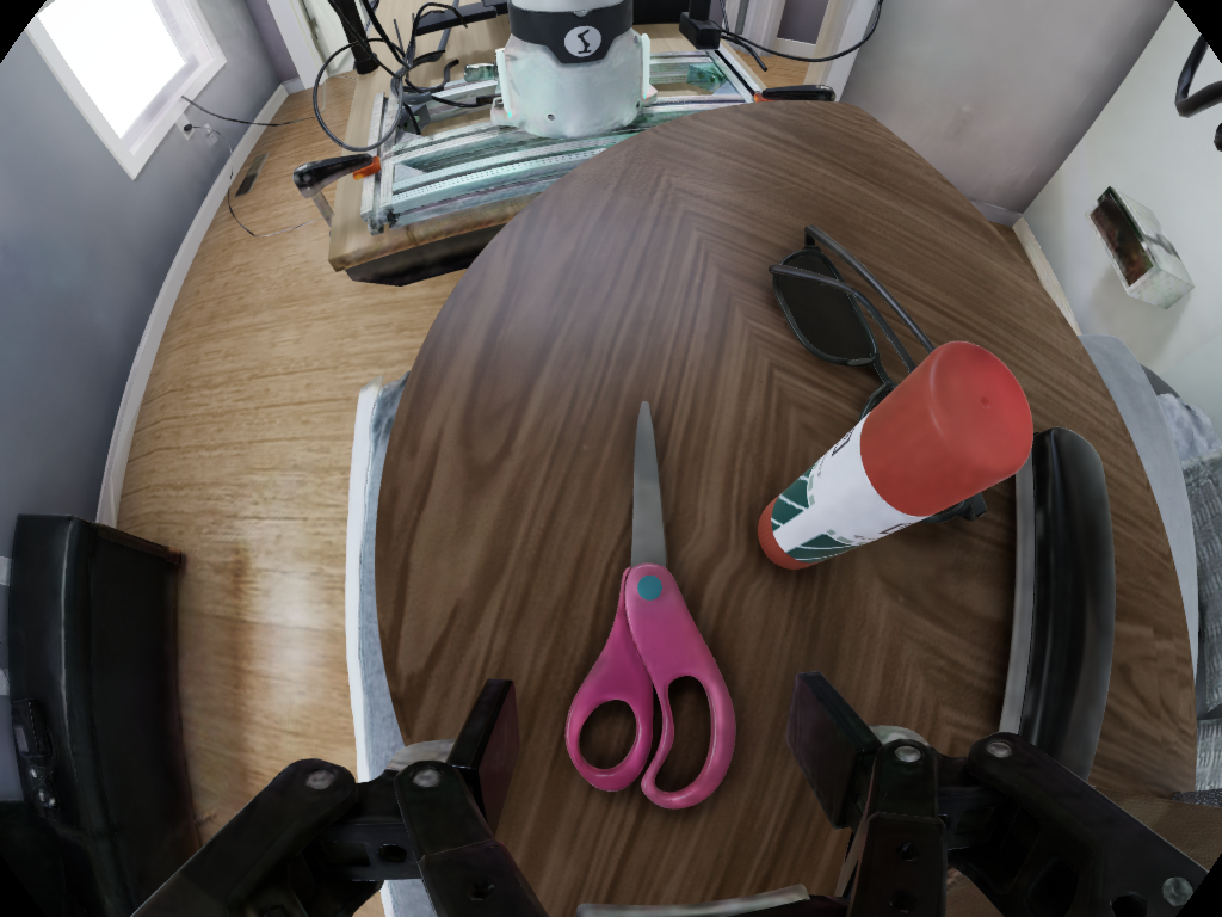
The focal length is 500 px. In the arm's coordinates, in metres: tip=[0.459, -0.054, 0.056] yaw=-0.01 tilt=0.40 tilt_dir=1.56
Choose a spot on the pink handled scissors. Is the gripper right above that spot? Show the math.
Pink handled scissors: at (633, 646)
Where the gripper would land: (647, 691)
Offset right in the picture ≈ -0.004 m
Offset up in the picture ≈ 0.014 m
Picture right, in the arm's axes = (cos(yaw), sin(yaw)) = (cos(-0.01), sin(-0.01)) = (1.000, -0.010)
Picture up, in the arm's axes = (-sin(yaw), cos(yaw)) = (0.010, 1.000)
Move = offset right × picture right + offset up × picture up = -0.004 × (1.000, -0.010) + 0.014 × (0.010, 1.000) = (-0.004, 0.014) m
Target = tip + move = (0.459, -0.054) + (-0.004, 0.014) = (0.455, -0.040) m
Distance to move = √((-0.004)² + 0.014²) = 0.015 m
Lined up (within 0.02 m)? 0.015 < 0.02, so yes
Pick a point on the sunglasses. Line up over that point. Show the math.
Sunglasses: at (820, 324)
Where the gripper would land: (647, 691)
Offset right in the picture ≈ 0.080 m
Offset up in the picture ≈ 0.139 m
Picture right, in the arm's axes = (cos(yaw), sin(yaw)) = (cos(-0.01), sin(-0.01)) = (1.000, -0.010)
Picture up, in the arm's axes = (-sin(yaw), cos(yaw)) = (0.010, 1.000)
Move = offset right × picture right + offset up × picture up = 0.080 × (1.000, -0.010) + 0.139 × (0.010, 1.000) = (0.081, 0.138) m
Target = tip + move = (0.459, -0.054) + (0.081, 0.138) = (0.540, 0.084) m
Distance to move = √(0.081² + 0.138²) = 0.160 m
Lined up before moving (within 0.02 m)? 0.160 ≥ 0.02, so no
